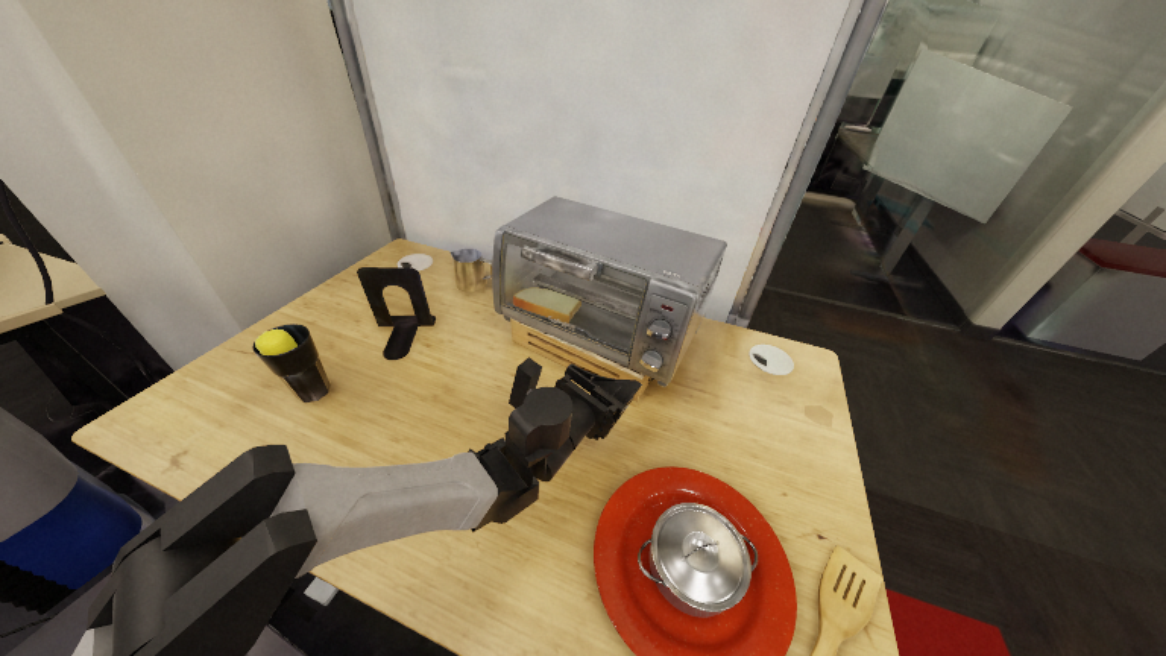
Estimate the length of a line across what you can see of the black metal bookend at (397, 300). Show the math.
Real span ≈ 16.5 cm
Edge pixels: (387, 267), (411, 343)
Span in the image = √((411 − 387)² + (343 − 267)²) = 80 px
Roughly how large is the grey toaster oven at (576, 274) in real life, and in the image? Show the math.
Real span ≈ 40.4 cm
Edge pixels: (493, 247), (704, 317)
Span in the image = √((704 − 493)² + (317 − 247)²) = 222 px
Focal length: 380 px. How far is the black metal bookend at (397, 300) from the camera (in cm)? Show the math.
Depth = focal length × real span ÷ span in the image = 380 × 16.5 ÷ 80 = 78.4 cm
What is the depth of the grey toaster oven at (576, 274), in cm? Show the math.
Depth = focal length × real span ÷ span in the image = 380 × 40.4 ÷ 222 = 69.2 cm
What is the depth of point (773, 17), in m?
0.632
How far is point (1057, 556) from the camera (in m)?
1.348
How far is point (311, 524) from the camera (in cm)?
24.9
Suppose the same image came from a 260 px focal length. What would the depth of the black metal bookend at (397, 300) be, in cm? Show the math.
Depth = focal length × real span ÷ span in the image = 260 × 16.5 ÷ 80 = 53.6 cm
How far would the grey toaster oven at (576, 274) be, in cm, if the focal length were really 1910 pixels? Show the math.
Depth = focal length × real span ÷ span in the image = 1910 × 40.4 ÷ 222 = 347.6 cm
